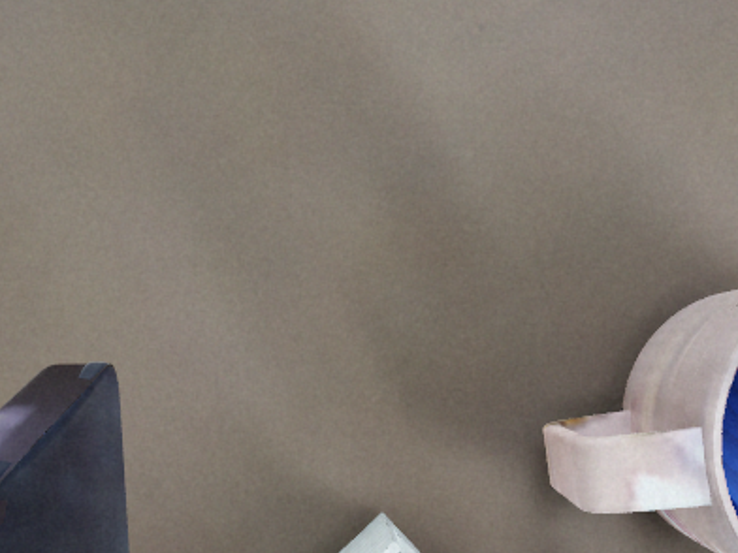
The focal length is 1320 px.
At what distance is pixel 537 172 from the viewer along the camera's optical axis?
0.38m

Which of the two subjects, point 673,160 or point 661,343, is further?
point 673,160

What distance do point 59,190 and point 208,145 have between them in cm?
4.3

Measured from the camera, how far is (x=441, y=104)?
0.38 metres

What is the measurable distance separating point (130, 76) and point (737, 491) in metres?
0.20

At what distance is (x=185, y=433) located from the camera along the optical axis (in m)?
0.37

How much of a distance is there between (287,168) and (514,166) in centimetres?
6.6

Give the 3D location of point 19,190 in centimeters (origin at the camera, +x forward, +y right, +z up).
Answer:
(37.6, -9.8, 2.4)

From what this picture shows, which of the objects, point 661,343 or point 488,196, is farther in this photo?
point 488,196

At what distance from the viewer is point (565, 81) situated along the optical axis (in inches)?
15.16

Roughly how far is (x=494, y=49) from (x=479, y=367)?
93 millimetres

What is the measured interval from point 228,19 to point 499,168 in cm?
8.9

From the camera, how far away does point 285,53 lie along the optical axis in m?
0.38

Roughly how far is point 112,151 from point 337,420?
100 mm

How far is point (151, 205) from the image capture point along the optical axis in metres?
0.38

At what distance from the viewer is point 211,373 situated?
0.38 m

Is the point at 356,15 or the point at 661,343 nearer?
the point at 661,343

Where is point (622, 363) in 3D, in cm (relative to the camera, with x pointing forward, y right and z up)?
(38.1, 7.4, -2.6)

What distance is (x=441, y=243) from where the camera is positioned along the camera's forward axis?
381mm

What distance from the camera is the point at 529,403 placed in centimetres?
37.9

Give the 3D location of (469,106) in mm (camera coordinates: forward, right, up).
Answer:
(383, 29, 50)
